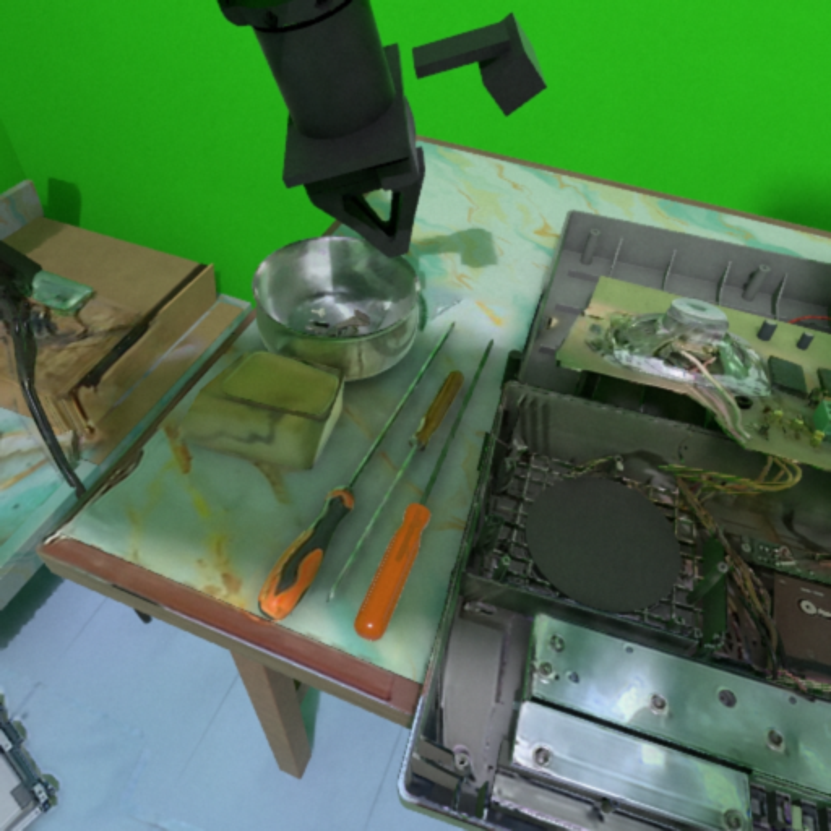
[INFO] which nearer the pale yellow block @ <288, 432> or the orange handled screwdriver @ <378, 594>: orange handled screwdriver
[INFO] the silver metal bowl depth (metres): 0.527
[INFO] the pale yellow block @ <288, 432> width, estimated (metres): 0.094
